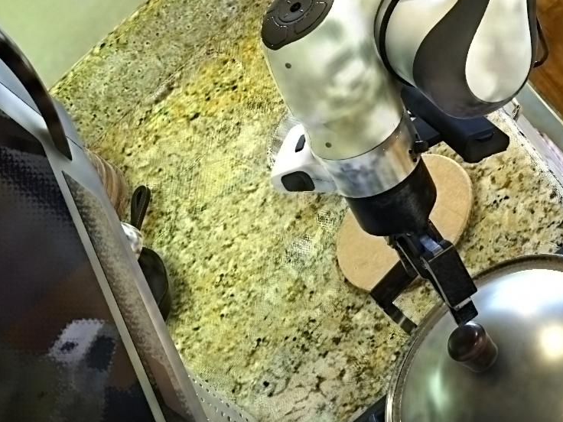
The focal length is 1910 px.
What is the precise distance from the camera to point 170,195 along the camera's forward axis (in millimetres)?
2461

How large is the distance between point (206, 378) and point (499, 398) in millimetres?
556

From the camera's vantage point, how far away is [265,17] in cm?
154.5

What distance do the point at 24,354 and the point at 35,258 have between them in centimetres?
16.0

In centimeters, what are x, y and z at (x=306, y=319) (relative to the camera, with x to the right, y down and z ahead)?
(2.8, 12.4, 217.9)

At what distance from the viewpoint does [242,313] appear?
2253mm

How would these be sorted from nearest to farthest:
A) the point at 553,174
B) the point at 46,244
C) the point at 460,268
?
the point at 46,244, the point at 460,268, the point at 553,174

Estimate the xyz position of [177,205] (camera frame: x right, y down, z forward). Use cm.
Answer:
(-13.3, -0.7, 244.2)

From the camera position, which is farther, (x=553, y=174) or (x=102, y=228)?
(x=553, y=174)

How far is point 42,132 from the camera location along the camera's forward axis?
1.555 m

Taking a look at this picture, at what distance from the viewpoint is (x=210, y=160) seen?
2.450 m

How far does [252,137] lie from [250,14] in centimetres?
22.4

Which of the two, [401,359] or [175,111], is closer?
[401,359]

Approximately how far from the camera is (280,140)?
7.605 feet

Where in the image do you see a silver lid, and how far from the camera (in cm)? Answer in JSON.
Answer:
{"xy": [461, 385], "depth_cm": 178.9}

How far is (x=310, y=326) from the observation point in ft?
7.119

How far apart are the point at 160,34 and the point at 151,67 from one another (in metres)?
0.051

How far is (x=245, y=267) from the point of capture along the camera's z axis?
2295mm
